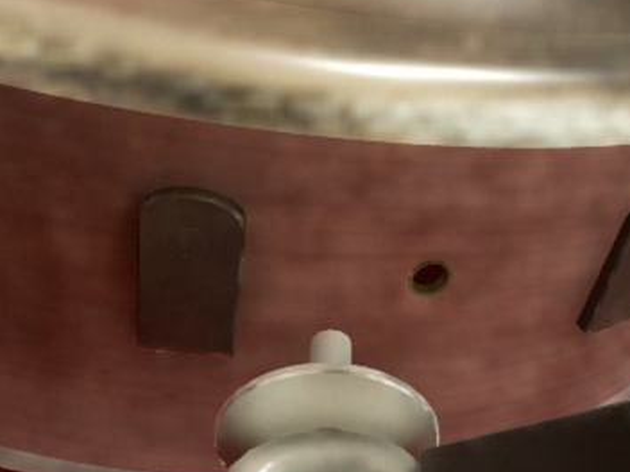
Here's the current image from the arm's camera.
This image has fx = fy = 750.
Query: How far into the scene is pixel <204, 152>, counting from the camera in m?
Result: The depth is 0.107 metres.
Query: Quick one: depth of pixel <612, 59> in m?
Result: That's 0.118 metres.
Query: distance from camera to pixel <518, 181> in m?
Result: Roughly 0.116 metres.
Query: Range to pixel <344, 401> in m?
Result: Estimated at 0.085 metres.
Query: Which of pixel <219, 120> or pixel <371, 286> is the shorter distance from the camera?
Result: That's pixel <219, 120>.
Query: What distance separates pixel <612, 59> from pixel <219, 120> in m?
Result: That's roughly 0.064 metres.
Query: What's the depth to pixel <283, 344> in m?
Result: It's 0.130 metres away.
Query: how far is it pixel <518, 181> to pixel <204, 152>
Report lengths in m.
Result: Estimated: 0.048 metres.
